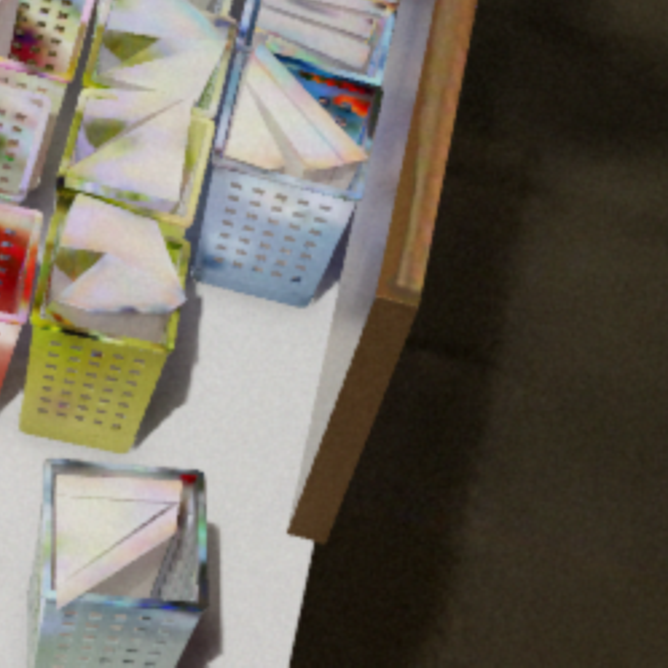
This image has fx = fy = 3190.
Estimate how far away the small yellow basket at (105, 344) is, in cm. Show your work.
True size ≈ 7.2 cm
Edges: (30, 321), (174, 350)
Size in pixels = sqrt((174 - 30)^2 + (350 - 321)^2) = 147 px
Distance = focal length * true size / size in pixels = 3190 * 7.2 / 147 = 156.2 cm
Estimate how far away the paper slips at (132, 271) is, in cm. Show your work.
True size ≈ 6.6 cm
Edges: (56, 255), (179, 281)
Size in pixels = sqrt((179 - 56)^2 + (281 - 255)^2) = 126 px
Distance = focal length * true size / size in pixels = 3190 * 6.6 / 126 = 167.1 cm
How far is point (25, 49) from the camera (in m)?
1.75
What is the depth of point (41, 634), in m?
1.50
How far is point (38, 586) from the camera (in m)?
1.53
